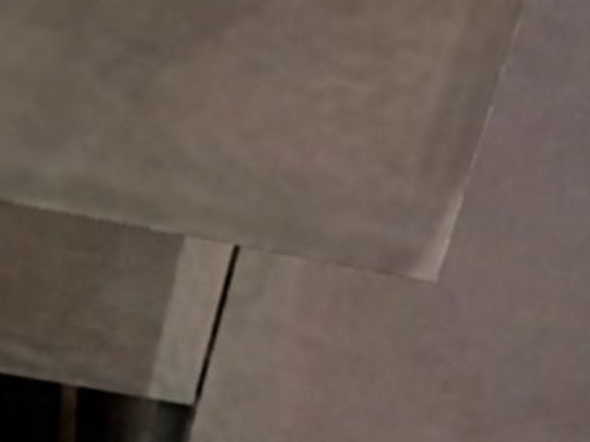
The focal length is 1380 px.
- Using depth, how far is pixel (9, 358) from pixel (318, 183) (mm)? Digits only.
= 426
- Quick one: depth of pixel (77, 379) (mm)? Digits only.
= 793
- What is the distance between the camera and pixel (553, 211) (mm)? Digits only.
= 791
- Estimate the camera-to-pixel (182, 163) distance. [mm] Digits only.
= 394
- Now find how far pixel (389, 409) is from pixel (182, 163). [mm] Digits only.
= 459
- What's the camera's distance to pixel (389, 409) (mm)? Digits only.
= 826
